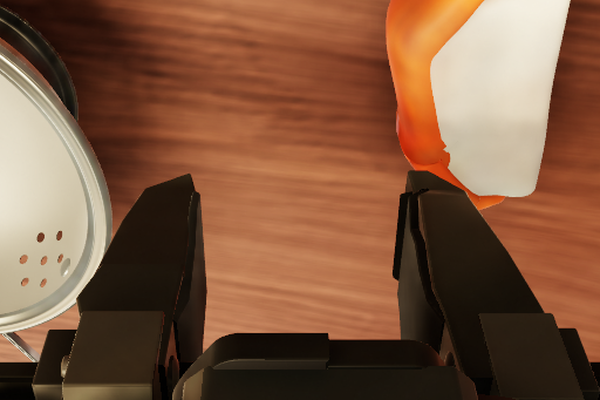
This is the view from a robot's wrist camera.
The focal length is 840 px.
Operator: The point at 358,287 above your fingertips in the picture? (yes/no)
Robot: No.
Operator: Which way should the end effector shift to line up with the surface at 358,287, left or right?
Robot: Right.
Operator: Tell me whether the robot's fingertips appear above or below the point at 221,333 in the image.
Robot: Above.
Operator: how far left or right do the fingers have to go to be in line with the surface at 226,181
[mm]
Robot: Left 18 mm.
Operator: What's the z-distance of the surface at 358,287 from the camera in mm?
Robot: 236 mm.
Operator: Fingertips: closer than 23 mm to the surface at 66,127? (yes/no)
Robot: No.
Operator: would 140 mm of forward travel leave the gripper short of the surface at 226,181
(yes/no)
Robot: No.
